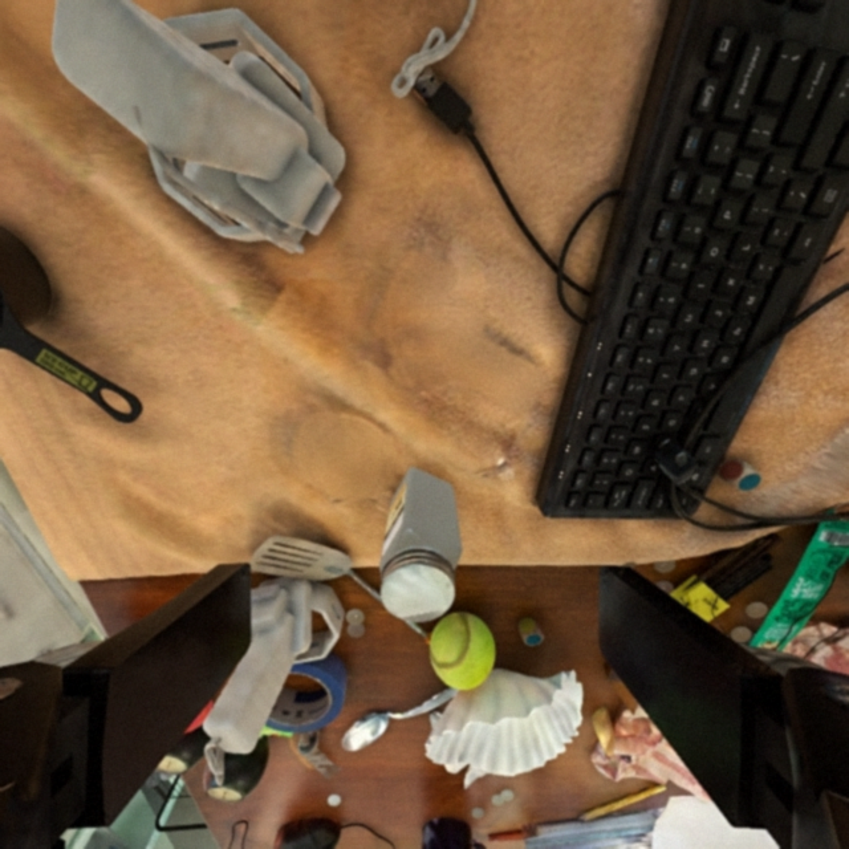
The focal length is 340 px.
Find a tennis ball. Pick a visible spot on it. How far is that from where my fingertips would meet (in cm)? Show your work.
Where the fingertips would meet: at (423, 582), depth ≈ 9.7 cm
Tennis ball: at (474, 645), depth ≈ 31.3 cm
Ahead = object depth - fingertip depth = 31.3 - 9.7 = 21.6 cm
Right of the fingertips ≈ 4.6 cm
Down from the fingertips ≈ 15.8 cm
Straight-line distance = √(ahead² + right² + down²) = √(21.6² + 4.6² + 15.8²) = 27.2 cm
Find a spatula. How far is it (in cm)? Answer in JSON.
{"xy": [341, 564], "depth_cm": 31.8}
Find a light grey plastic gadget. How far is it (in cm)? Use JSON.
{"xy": [272, 621], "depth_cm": 29.1}
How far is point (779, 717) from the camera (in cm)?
4.4
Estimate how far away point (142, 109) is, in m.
0.10
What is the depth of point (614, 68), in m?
0.19
